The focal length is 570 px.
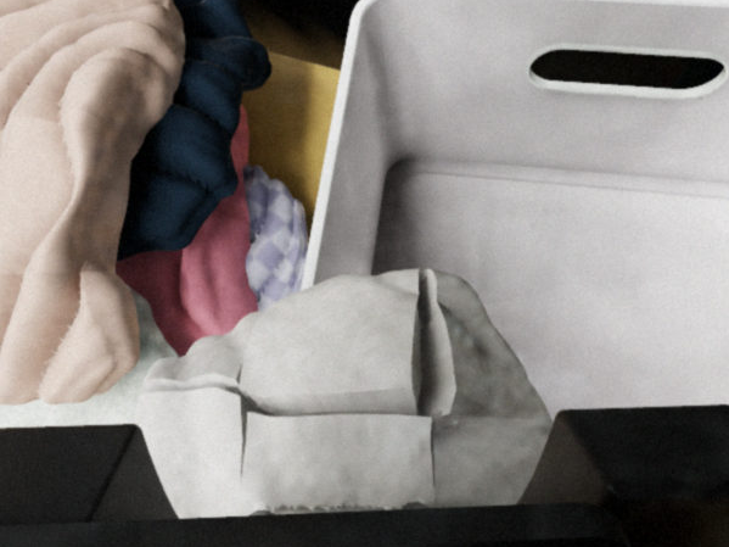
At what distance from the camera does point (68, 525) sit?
0.131 feet

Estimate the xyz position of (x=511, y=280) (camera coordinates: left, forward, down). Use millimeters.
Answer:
(-101, 393, 5)

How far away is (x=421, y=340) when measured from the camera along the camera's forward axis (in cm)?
16.6

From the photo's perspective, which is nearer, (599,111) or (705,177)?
(599,111)

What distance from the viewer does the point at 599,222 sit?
1.319 ft

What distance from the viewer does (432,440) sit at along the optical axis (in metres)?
0.15

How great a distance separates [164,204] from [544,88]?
0.22 meters

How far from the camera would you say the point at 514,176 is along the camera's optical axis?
16.51 inches

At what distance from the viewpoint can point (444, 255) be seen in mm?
402

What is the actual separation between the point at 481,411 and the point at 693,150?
31.0cm

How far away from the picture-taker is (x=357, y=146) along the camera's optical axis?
303 mm

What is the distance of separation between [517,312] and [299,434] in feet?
0.91

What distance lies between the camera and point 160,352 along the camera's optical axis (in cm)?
30.7

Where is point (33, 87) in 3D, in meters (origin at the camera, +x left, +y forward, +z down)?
(0.157, 0.271, -0.088)

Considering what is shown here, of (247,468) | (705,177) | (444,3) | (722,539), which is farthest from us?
(705,177)

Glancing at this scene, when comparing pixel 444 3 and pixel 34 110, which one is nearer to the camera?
pixel 34 110

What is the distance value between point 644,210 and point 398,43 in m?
0.21
